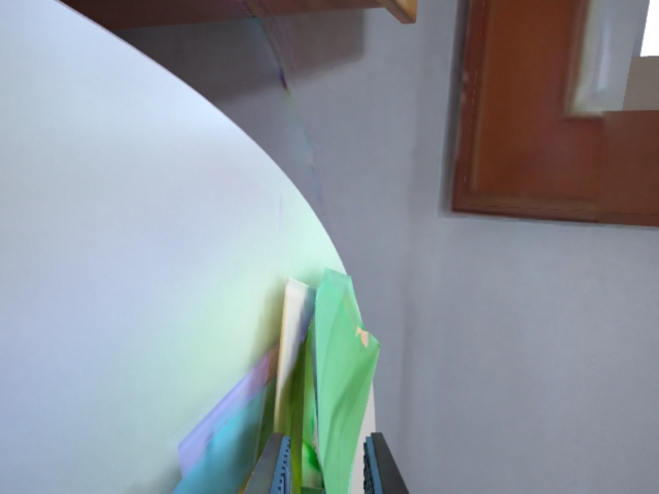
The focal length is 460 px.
[request] Relative to the hand, does the spot at column 362, row 375 fall on the left or right? Tell me briefly.
[reply] Right, I think.
[request] whats the distance gripper tips -> the spot at column 305, row 220
Tell me briefly.
[reply] Estimated at 11.5 centimeters.
[request] What is the depth value of the spot at column 362, row 375? Tell me briefly.
[reply] The spot at column 362, row 375 sits about 32.1 centimeters away.
[request] Approach-axis distance from fingertips to the spot at column 348, row 437, please. Tell me briefly.
[reply] I'd say 11.2 centimeters.
